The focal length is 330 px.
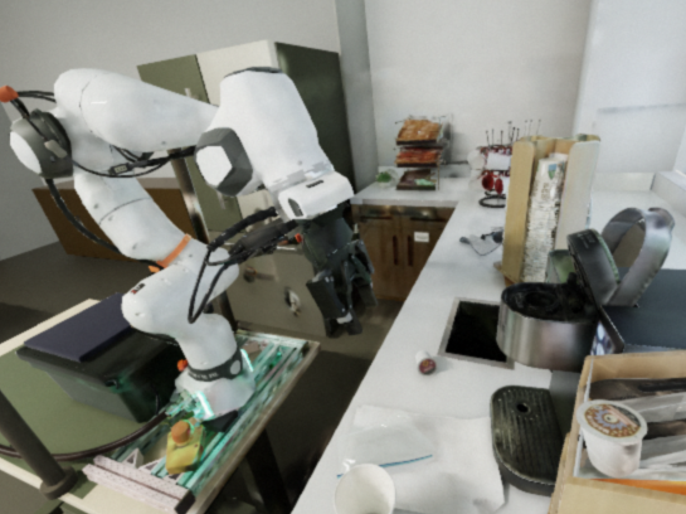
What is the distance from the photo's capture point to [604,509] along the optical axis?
9.16 inches

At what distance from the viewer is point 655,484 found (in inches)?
9.15

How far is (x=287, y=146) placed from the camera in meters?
0.389

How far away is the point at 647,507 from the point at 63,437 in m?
1.218

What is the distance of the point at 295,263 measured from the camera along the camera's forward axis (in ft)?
6.916

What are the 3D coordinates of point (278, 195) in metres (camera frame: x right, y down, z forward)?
(-0.073, -0.074, 0.412)

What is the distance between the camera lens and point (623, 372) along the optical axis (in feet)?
1.085

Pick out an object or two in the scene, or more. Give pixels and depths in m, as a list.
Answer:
- clear zip bag (408, 444): 0.599 m
- coffee cup (371, 485): 0.511 m
- black storage bin (137, 349): 0.917 m
- coffee maker drip tray (514, 415): 0.599 m
- white coffee pod (617, 422): 0.256 m

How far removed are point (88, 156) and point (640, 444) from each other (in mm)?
857

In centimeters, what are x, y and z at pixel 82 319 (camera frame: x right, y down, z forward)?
(-74.8, 18.1, 106.0)

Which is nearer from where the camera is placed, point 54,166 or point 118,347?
point 54,166

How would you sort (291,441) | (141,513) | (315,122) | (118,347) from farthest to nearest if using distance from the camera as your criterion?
1. (315,122)
2. (291,441)
3. (118,347)
4. (141,513)

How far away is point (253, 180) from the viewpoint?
0.436 m

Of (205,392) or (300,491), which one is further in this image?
(300,491)

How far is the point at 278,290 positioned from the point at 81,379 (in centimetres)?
140.8

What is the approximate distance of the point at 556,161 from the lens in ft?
2.718

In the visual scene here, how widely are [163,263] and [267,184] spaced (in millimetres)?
478

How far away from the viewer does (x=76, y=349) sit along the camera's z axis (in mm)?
921
